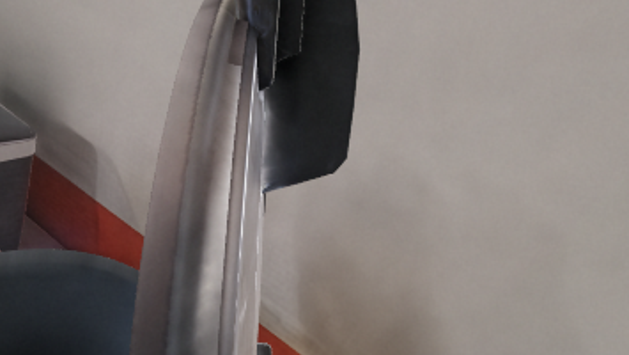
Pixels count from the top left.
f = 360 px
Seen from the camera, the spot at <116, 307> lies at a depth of 47.8 centimetres.
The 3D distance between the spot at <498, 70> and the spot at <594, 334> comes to 34.0 centimetres.
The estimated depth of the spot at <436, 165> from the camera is 50.1 centimetres.
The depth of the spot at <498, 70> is 45.3 centimetres.
